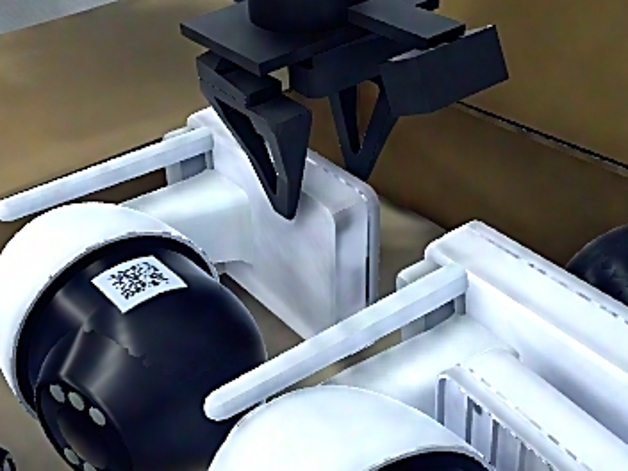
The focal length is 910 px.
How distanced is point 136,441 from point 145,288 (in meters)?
0.07

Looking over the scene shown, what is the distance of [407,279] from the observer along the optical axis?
0.41 m

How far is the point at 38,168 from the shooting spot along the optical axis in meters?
0.52

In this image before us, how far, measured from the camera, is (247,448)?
327 millimetres

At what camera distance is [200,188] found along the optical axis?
51.5 centimetres

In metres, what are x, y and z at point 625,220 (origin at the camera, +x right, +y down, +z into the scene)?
(0.164, -0.008, 0.490)

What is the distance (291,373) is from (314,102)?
28.7 centimetres

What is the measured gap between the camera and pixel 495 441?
1.107 ft

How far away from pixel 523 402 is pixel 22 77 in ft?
1.41

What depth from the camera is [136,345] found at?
37.2 cm

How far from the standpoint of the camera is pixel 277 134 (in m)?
0.40

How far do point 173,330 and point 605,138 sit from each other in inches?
10.34

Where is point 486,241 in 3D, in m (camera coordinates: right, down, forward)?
(0.076, 0.003, 0.407)

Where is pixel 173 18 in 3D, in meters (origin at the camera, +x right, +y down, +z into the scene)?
(-0.105, -0.162, 0.682)

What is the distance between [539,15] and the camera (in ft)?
1.82

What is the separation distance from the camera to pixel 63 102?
0.59 m
